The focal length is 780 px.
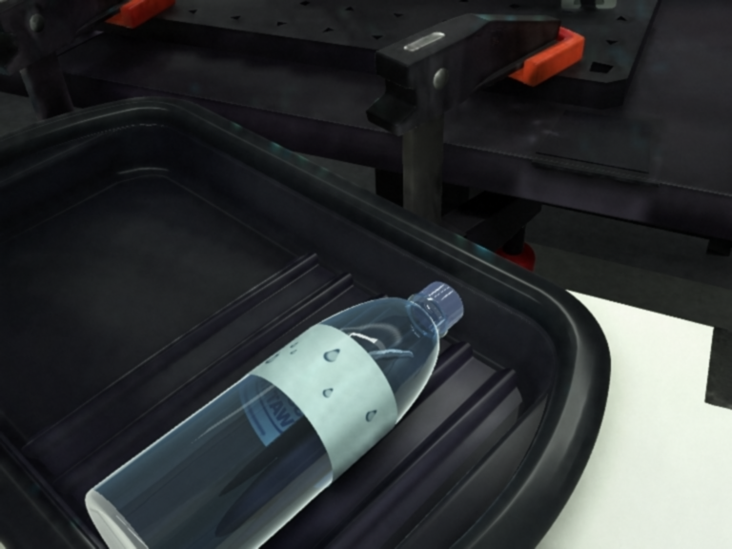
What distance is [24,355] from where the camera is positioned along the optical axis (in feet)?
0.837

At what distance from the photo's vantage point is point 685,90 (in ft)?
1.093

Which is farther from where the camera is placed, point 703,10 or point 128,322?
point 703,10

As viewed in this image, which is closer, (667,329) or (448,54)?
(667,329)

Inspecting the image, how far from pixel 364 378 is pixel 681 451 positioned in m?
0.094

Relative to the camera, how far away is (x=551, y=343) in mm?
222

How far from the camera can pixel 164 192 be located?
1.060ft

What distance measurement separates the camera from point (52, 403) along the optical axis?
23.9 cm

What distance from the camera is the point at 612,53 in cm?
33.5

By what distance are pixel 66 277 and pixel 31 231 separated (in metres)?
0.038

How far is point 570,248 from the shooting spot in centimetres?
152.1

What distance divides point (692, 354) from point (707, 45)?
0.184m

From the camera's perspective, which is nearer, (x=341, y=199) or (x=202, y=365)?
(x=202, y=365)

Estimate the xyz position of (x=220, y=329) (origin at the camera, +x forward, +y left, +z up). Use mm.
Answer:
(259, 48, -18)

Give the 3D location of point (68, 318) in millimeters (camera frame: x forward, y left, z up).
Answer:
(266, 102, -15)

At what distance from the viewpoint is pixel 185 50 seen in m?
0.390

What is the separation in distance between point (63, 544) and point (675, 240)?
1.517 metres
